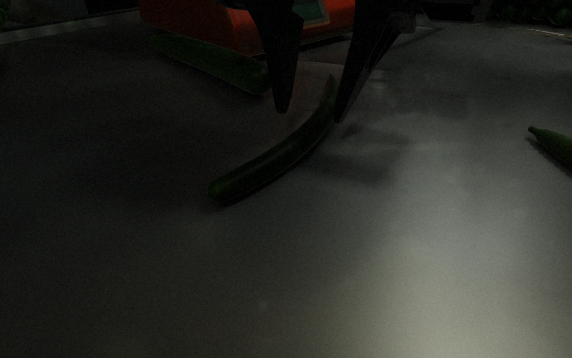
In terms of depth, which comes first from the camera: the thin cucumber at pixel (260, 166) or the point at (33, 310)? The nearer one is the point at (33, 310).
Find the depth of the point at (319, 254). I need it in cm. The depth is 15.8 cm.
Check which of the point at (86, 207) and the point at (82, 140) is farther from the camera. I think the point at (82, 140).
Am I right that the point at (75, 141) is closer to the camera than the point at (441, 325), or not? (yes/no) No.
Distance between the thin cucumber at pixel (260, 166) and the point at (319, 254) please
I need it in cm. Best guess: 6.2 cm.
